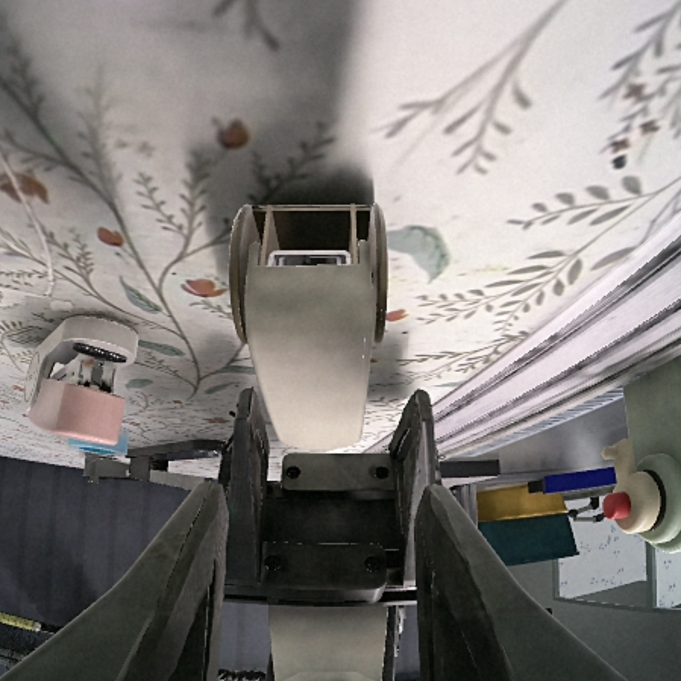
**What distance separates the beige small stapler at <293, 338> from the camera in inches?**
3.3

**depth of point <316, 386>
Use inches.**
3.7

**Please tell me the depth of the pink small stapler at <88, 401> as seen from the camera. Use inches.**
5.4

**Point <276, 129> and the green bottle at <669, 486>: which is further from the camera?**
green bottle at <669, 486>

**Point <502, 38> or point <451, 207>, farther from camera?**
point <451, 207>

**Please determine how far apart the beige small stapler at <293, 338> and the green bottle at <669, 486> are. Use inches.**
7.5

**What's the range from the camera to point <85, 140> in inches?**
3.0

